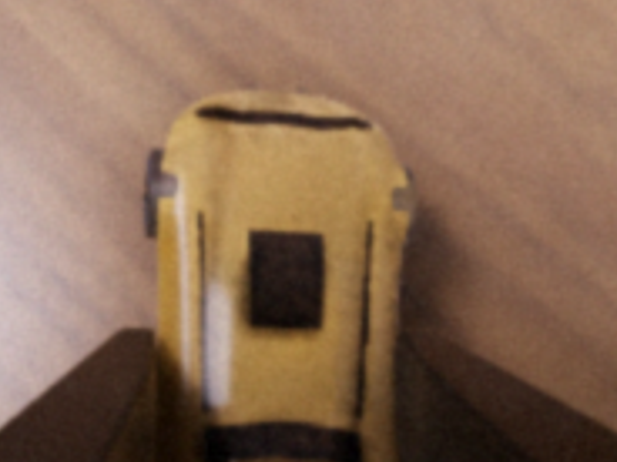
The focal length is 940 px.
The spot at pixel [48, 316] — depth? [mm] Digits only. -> 131
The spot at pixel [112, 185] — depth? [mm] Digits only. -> 134
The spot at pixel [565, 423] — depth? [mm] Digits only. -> 83
